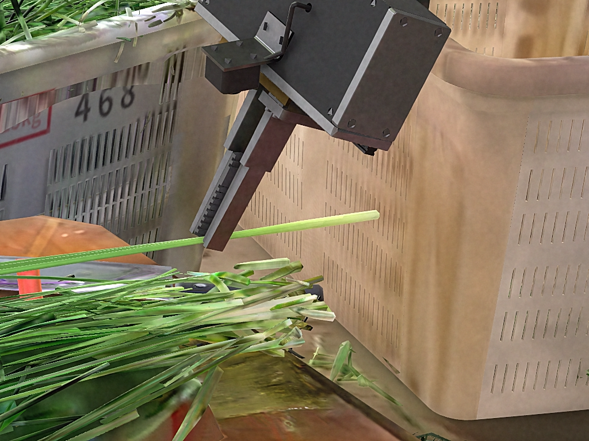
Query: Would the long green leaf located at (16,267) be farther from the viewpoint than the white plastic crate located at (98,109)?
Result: Nope.
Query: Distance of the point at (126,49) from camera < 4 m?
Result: Yep.
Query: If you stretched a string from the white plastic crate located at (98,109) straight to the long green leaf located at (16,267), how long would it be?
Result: Approximately 0.71 m.
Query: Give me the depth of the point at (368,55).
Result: Approximately 1.25 m.
